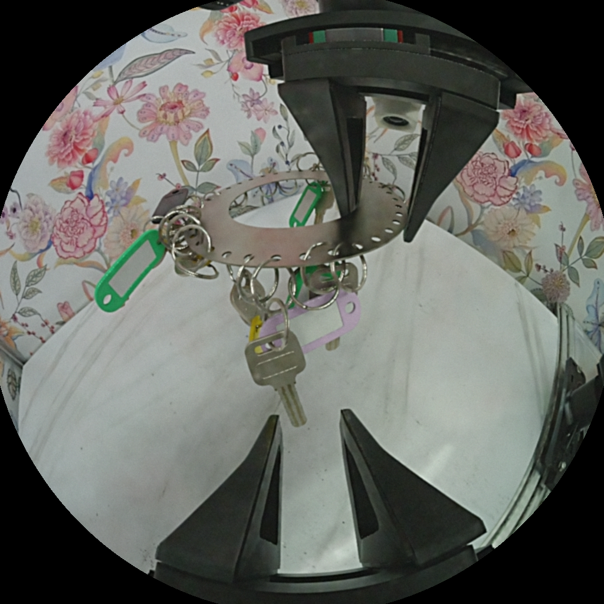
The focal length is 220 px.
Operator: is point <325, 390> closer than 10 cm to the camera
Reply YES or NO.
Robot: NO.
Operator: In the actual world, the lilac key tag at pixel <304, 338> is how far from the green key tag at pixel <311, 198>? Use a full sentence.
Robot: The lilac key tag at pixel <304, 338> and the green key tag at pixel <311, 198> sit about 12.8 cm from each other.
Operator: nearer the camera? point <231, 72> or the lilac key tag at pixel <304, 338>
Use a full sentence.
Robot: The nearer to the camera, of point <231, 72> and the lilac key tag at pixel <304, 338>, is the lilac key tag at pixel <304, 338>.
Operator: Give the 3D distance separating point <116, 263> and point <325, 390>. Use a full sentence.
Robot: The actual distance between point <116, 263> and point <325, 390> is close to 20.7 cm.
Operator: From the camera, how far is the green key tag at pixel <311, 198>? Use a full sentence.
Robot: From the viewpoint of this photo, the green key tag at pixel <311, 198> is 16.8 cm away.
